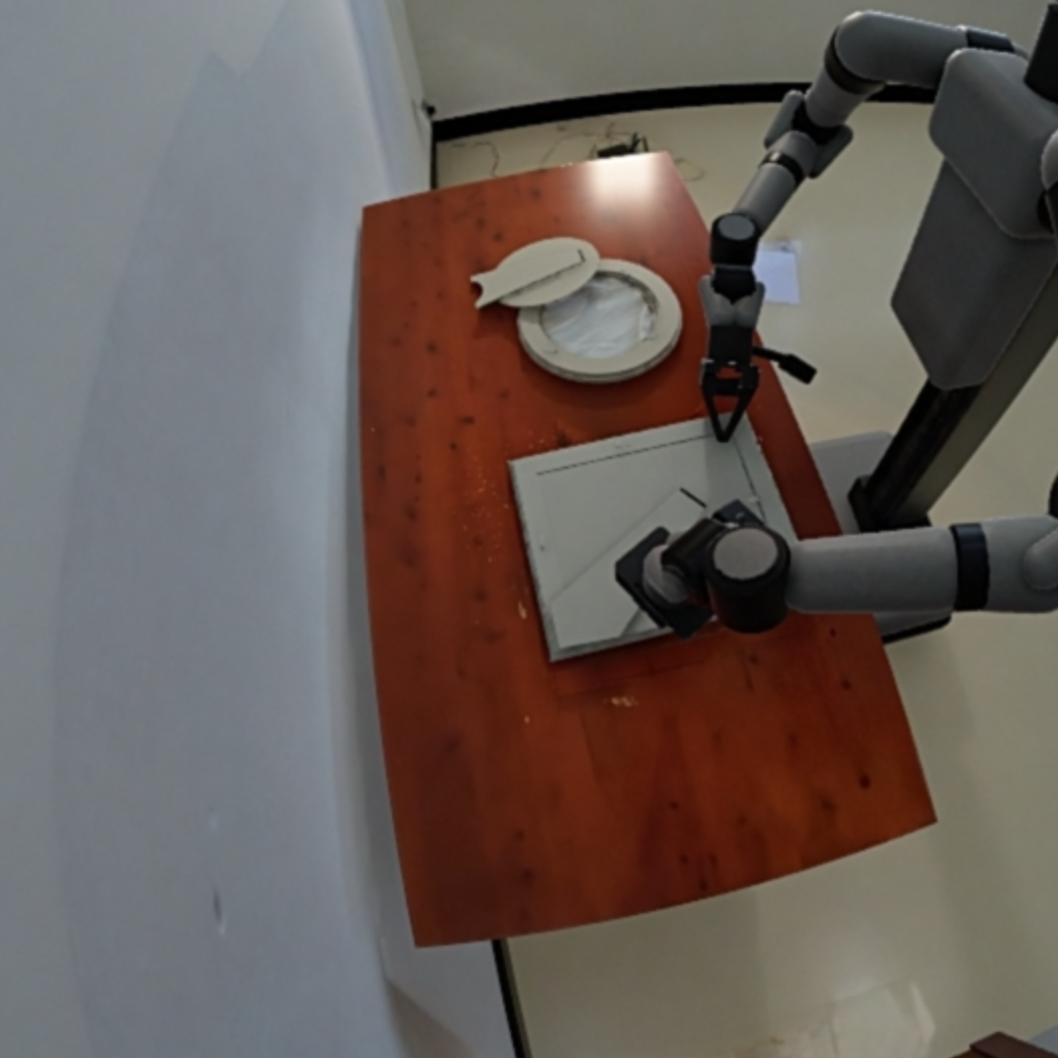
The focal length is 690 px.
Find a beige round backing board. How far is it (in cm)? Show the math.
Location: (521, 276)
Opposite edges: (482, 293), (597, 255)
Apparent size = sqrt((597 - 482)^2 + (293 - 255)^2) = 121 px
Physical size ≈ 18.4 cm
Depth = focal length * physical size / apparent size = 690 * 18.4 / 121 = 104.9 cm
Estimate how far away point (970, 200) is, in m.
0.627
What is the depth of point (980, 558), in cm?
41.2
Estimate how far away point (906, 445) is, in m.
1.154
